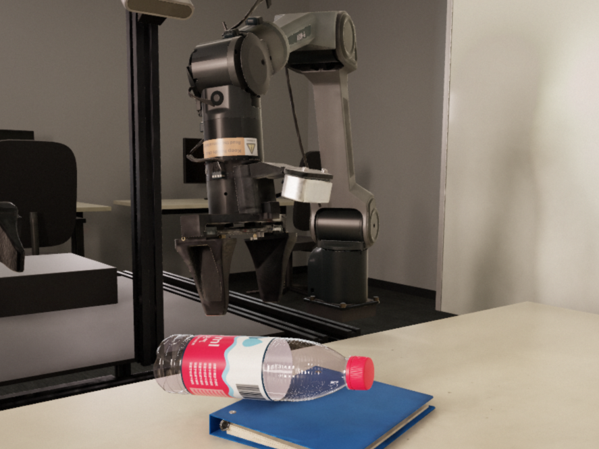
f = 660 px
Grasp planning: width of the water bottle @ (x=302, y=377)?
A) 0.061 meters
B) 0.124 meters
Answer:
A
